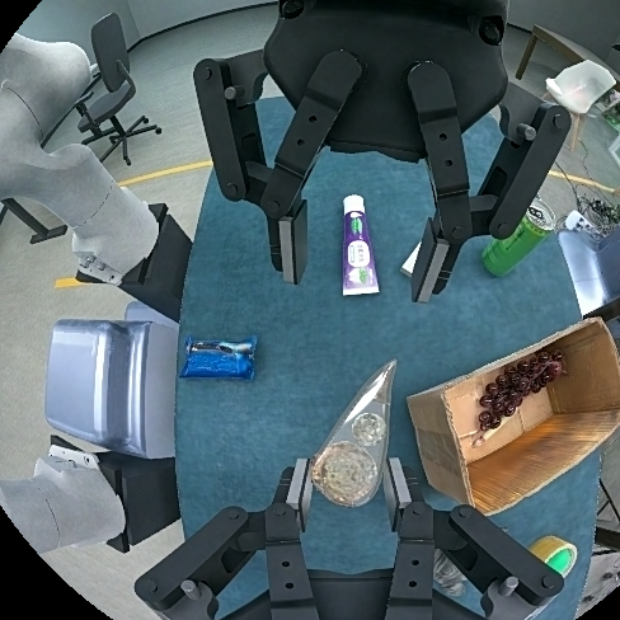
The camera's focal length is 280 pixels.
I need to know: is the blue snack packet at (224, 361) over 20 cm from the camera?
Yes
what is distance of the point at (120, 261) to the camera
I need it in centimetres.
42.4 cm or so.
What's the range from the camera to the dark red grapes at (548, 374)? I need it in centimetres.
28.0 cm, roughly.
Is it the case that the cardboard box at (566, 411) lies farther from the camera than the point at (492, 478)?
Yes
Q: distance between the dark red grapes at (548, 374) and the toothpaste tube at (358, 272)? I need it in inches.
Looks like 12.3 in.
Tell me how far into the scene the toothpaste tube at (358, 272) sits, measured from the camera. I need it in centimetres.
About 40.4 cm.
